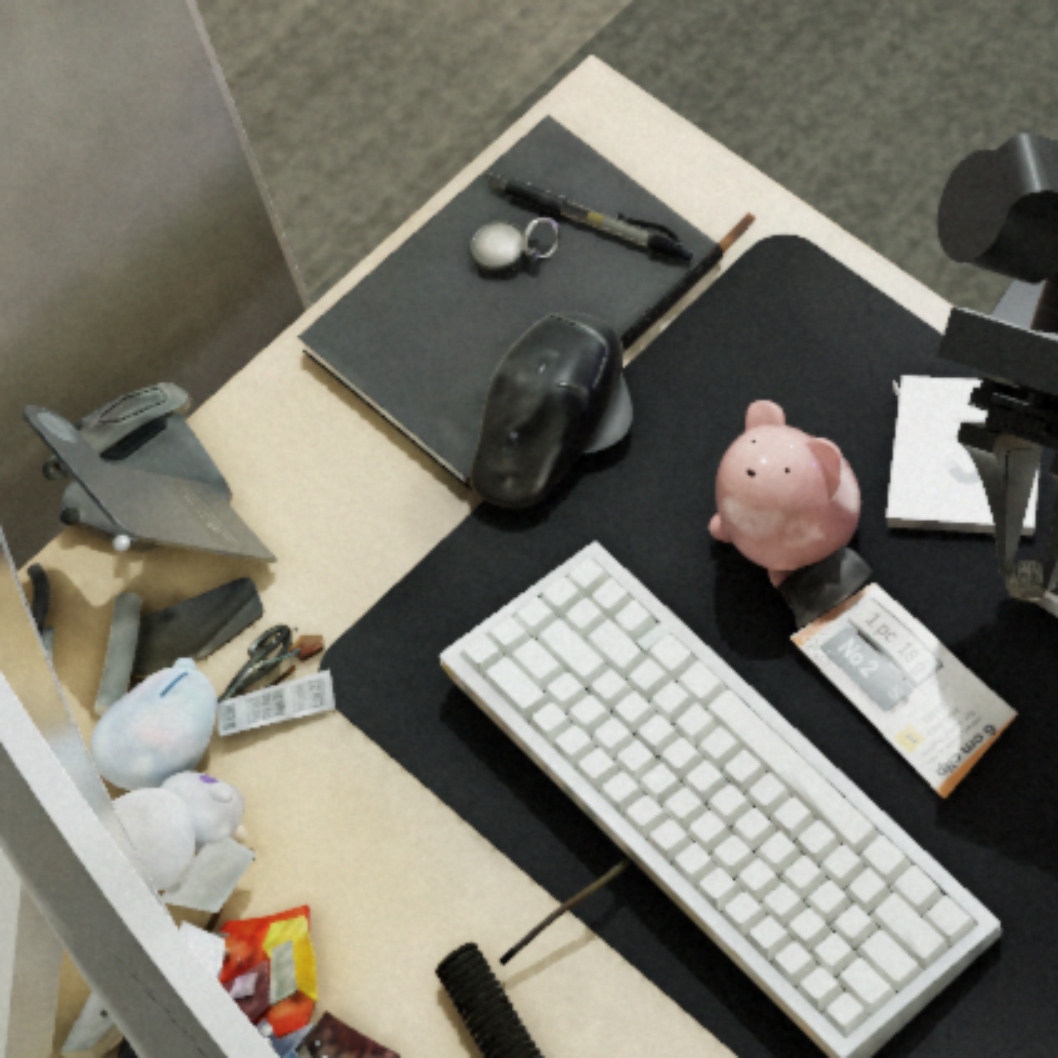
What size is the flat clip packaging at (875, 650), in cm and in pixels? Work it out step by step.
Physical size ≈ 14.5 cm
Edges: (795, 570), (980, 755)
Apparent size = √((980 - 795)² + (755 - 570)²) = 262 px
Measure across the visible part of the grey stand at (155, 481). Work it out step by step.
Physical size ≈ 8.7 cm
Edges: (73, 525), (207, 454)
Apparent size = √((207 - 73)² + (525 - 454)²) = 152 px
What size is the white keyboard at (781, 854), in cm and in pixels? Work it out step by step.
Physical size ≈ 32.1 cm
Edges: (521, 595), (929, 1002)
Apparent size = √((929 - 521)² + (1002 - 595)²) = 576 px
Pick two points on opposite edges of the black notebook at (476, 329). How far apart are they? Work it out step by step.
Physical size ≈ 21.6 cm
Edges: (381, 417), (637, 182)
Apparent size = √((637 - 381)² + (417 - 182)²) = 348 px
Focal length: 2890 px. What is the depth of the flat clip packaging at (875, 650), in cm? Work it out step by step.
Distance from the camera = focal length · physical size / apparent size = 2890 · 14.5 / 262 = 159.9 cm
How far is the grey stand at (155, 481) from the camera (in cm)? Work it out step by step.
Distance from the camera = focal length · physical size / apparent size = 2890 · 8.7 / 152 = 165.4 cm
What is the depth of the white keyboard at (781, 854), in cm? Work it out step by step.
Distance from the camera = focal length · physical size / apparent size = 2890 · 32.1 / 576 = 161.1 cm
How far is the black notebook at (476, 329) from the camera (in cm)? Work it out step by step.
Distance from the camera = focal length · physical size / apparent size = 2890 · 21.6 / 348 = 179.4 cm
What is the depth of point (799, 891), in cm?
150.5
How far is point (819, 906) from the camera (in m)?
1.496
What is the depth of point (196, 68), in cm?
173.9
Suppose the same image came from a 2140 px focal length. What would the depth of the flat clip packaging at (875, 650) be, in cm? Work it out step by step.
Distance from the camera = focal length · physical size / apparent size = 2140 · 14.5 / 262 = 118.4 cm
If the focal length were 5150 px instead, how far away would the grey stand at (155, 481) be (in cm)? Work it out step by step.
Distance from the camera = focal length · physical size / apparent size = 5150 · 8.7 / 152 = 294.8 cm
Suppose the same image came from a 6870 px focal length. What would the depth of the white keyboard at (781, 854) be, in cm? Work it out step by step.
Distance from the camera = focal length · physical size / apparent size = 6870 · 32.1 / 576 = 382.9 cm
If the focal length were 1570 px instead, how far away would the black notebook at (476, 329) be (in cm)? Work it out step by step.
Distance from the camera = focal length · physical size / apparent size = 1570 · 21.6 / 348 = 97.4 cm
